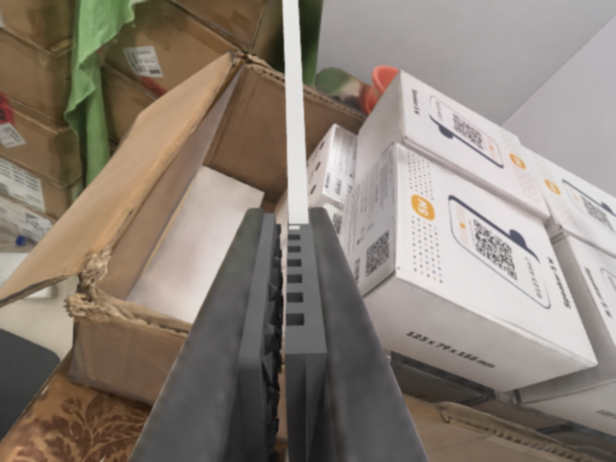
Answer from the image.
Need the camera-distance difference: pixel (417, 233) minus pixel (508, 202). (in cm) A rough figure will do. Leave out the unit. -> -9
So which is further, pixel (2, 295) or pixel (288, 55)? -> pixel (2, 295)
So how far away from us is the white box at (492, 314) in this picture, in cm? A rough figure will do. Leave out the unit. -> 21
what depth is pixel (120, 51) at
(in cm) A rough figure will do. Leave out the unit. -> 68
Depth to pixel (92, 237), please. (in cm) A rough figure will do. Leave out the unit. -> 21
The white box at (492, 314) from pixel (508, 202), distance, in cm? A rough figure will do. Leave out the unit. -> 14
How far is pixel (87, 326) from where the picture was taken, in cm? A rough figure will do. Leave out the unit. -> 20
